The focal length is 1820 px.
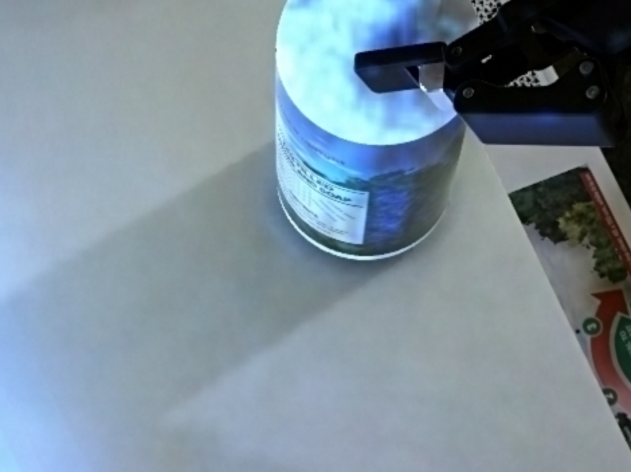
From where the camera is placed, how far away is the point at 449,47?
26.31 inches

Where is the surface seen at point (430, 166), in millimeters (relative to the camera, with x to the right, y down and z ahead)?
(49, -30, 781)

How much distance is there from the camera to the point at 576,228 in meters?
1.067

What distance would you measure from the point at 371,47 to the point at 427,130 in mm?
53

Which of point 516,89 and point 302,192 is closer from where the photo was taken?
point 516,89

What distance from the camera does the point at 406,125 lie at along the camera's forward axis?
730mm

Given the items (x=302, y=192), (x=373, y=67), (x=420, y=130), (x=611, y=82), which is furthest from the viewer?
(x=302, y=192)

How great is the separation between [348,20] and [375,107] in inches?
1.69

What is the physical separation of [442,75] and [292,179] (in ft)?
0.545

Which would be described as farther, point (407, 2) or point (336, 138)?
point (336, 138)

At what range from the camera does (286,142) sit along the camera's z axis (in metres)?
0.797

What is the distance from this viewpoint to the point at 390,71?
0.687 metres

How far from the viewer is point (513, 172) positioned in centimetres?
107.9

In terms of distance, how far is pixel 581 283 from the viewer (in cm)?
105.5

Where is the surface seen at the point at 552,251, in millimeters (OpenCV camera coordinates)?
(139, 9, 1061)

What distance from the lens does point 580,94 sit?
2.089 ft

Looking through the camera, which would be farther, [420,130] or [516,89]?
[420,130]

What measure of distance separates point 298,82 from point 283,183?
0.119m

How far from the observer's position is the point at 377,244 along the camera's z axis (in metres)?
0.852

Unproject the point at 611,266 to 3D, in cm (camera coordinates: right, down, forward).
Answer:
(17.3, 1.8, 105.9)

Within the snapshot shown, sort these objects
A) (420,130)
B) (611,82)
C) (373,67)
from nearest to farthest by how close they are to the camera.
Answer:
(611,82) < (373,67) < (420,130)

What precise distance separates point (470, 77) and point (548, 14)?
0.037m

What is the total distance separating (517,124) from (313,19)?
112 mm
